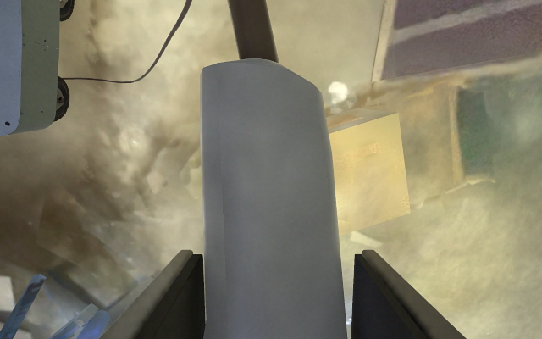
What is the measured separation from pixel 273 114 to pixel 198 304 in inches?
2.21

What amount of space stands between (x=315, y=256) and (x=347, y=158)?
2.802 feet

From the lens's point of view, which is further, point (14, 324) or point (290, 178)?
point (14, 324)

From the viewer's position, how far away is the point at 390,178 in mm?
914

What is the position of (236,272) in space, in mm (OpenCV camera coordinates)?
(-8, 24, 58)

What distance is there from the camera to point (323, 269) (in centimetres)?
6.2

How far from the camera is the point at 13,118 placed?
698mm

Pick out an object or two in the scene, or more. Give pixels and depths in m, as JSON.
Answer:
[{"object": "power cord", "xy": [185, 10], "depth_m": 0.321}]

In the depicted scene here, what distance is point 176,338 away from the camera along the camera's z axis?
5.3 cm

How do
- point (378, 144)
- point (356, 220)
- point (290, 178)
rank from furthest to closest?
point (356, 220) → point (378, 144) → point (290, 178)

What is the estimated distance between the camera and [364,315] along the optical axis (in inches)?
2.59

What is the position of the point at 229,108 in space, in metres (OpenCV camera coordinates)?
(-0.011, -0.016, 0.063)

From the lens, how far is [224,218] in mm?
60

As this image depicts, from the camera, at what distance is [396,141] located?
87.6 centimetres

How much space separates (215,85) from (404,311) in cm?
6.7

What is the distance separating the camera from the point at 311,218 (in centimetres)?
6.1

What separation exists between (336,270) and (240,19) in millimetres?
76

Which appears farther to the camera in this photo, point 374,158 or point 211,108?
point 374,158
